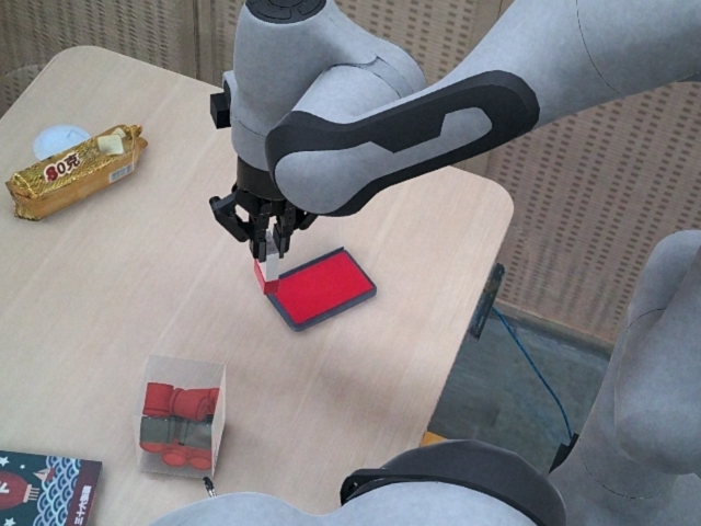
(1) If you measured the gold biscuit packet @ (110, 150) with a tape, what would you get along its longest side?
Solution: approx. 0.7 feet
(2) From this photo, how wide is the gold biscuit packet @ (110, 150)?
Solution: approx. 0.2 feet
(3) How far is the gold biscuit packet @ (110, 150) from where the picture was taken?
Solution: approx. 5.1 feet
